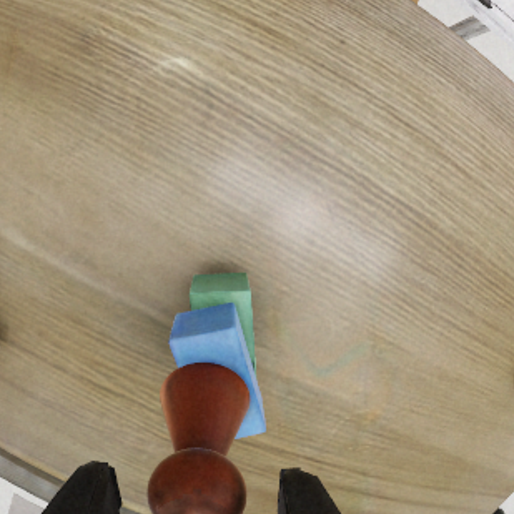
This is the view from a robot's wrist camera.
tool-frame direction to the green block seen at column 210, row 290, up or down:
up
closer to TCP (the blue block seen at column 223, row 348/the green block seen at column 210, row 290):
the blue block
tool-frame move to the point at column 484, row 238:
right by 17 centimetres, then up by 6 centimetres, then forward by 11 centimetres
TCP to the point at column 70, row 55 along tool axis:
11 centimetres
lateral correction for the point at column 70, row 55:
left
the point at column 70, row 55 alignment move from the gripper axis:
left by 7 centimetres, then up by 16 centimetres
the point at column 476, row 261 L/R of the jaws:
right
